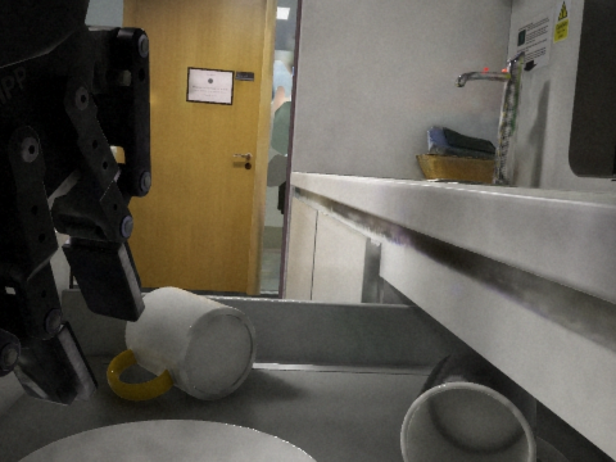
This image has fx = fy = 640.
estimated depth of the point at column 379, row 75: 175 centimeters.
measured depth of the point at column 558, row 374: 31 centimeters.
depth margin the white mug at column 189, row 333 over the point at column 60, row 162: 34 centimeters.
distance from the cupboard door at column 345, row 279 to the white mug at column 189, row 333: 33 centimeters.
